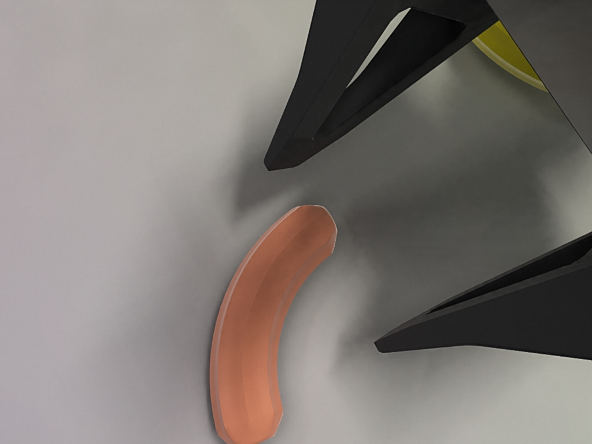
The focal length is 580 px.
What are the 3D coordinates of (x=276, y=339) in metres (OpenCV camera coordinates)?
(-0.006, 0.034, 0.170)

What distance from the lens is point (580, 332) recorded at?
9.9 centimetres

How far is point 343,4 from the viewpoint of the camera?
0.114 m

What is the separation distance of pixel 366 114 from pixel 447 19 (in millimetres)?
32

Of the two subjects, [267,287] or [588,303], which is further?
[267,287]

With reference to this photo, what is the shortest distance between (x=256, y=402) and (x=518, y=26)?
0.134 meters

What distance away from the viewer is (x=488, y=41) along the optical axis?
0.668 ft

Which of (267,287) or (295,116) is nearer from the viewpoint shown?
(295,116)

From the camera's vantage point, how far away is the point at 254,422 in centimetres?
15.4

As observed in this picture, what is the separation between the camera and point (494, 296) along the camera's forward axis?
115 millimetres

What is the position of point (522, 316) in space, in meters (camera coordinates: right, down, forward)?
(0.042, 0.018, 0.108)

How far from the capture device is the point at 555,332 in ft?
0.337

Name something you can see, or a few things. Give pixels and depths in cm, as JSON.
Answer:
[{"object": "orange curved cylinder", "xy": [255, 383], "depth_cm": 15.9}]

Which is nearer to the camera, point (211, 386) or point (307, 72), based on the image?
point (307, 72)

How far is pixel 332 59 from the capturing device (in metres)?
0.122

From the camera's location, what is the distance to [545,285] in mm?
101

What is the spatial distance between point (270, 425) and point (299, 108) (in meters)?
0.085
